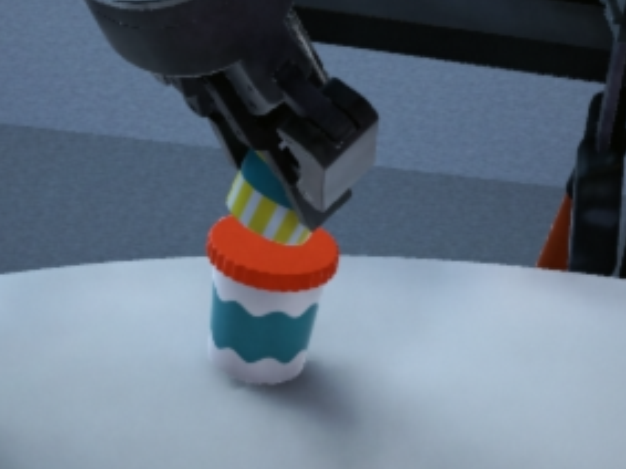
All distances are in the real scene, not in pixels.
Input: What's the spatial distance between the point at (x=253, y=182) and the point at (x=255, y=23)?
Output: Around 0.4 feet.
Input: How far back from the lens is the point at (x=355, y=222)?
Output: 10.8 feet from the camera.
Input: what is distance of the point at (x=253, y=182) to the camera
Output: Looks like 4.8 feet.
Input: The point at (x=363, y=306) — depth?
Output: Roughly 5.2 feet.
Input: Which one's further back, the point at (x=536, y=328) or the point at (x=317, y=169)?
Output: The point at (x=536, y=328) is the more distant one.
Input: which one is more distant the point at (x=255, y=23) or the point at (x=489, y=397)
Output: The point at (x=489, y=397) is further away.
Input: what's the real distance the point at (x=536, y=328) to the point at (x=363, y=306)
Output: I'd say 0.2 feet.
Input: Measure the point at (x=489, y=397) to the point at (x=355, y=222), straight line.
Output: 5.7 feet or so.
